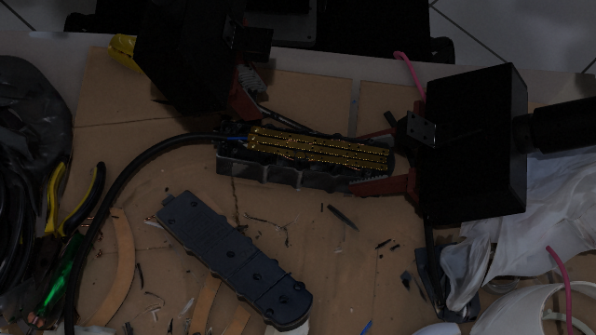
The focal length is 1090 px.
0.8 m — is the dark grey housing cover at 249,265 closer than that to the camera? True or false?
False

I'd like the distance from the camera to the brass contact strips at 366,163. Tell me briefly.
The brass contact strips at 366,163 appears at a camera distance of 1.055 m.

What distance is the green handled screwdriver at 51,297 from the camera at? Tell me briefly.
The distance between the lens and the green handled screwdriver at 51,297 is 0.986 m.

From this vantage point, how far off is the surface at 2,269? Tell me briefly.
The distance between the lens and the surface at 2,269 is 0.991 m.

